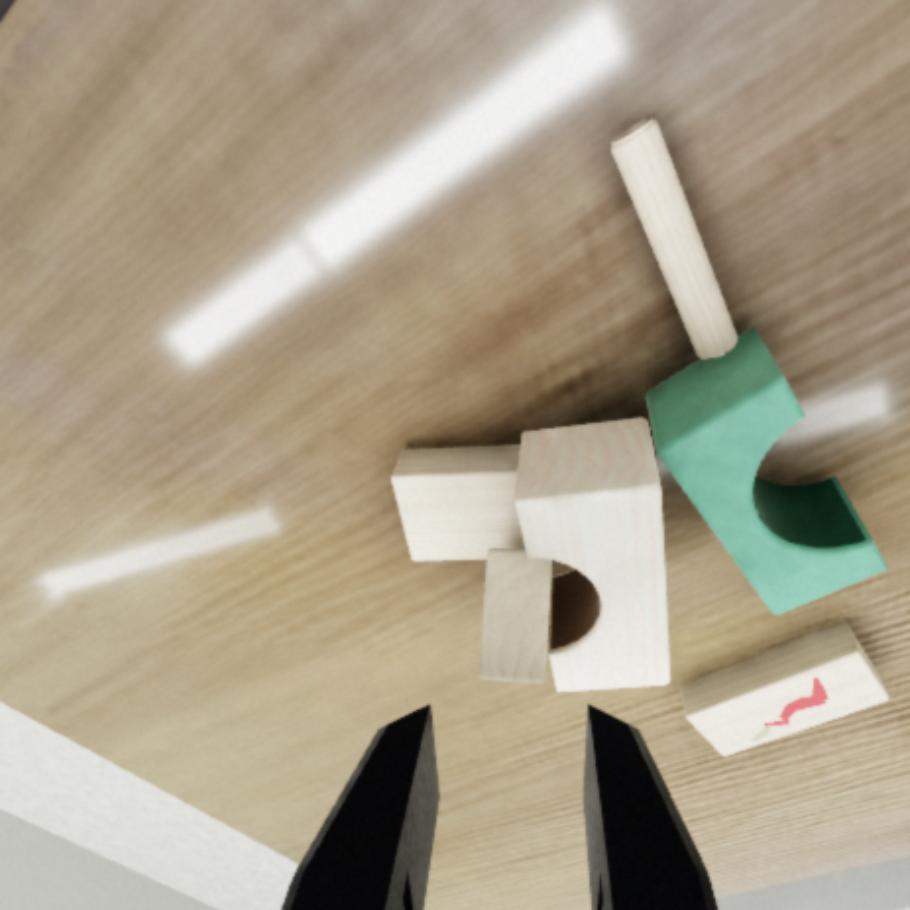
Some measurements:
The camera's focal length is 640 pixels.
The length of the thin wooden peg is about 0.047 m.
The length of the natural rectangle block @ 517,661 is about 0.027 m.
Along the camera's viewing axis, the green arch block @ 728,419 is 0.126 m out.
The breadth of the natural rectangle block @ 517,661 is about 0.013 m.
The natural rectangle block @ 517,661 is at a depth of 0.132 m.
